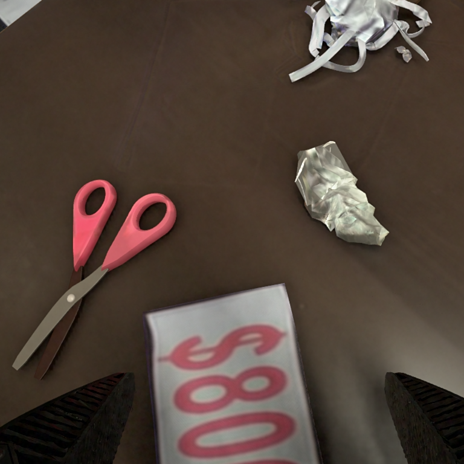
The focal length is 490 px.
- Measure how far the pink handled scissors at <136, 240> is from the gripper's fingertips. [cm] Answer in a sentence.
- It's 13.3 centimetres.
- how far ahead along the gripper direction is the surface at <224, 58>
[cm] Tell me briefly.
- Approx. 20.1 centimetres.
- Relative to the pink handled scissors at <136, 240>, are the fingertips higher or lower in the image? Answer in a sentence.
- The fingertips are lower in the image.
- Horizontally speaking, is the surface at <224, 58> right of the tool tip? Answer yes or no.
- no
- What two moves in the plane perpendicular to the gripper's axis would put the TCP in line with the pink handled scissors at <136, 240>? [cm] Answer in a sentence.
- Move 7.5 centimetres to the left and 1.3 centimetres up.
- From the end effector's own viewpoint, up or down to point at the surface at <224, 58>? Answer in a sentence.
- It's up.
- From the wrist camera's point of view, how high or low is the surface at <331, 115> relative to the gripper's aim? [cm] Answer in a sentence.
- It's 8.6 centimetres up.
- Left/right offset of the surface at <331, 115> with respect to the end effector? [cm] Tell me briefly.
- Just about 4.7 centimetres to the right.
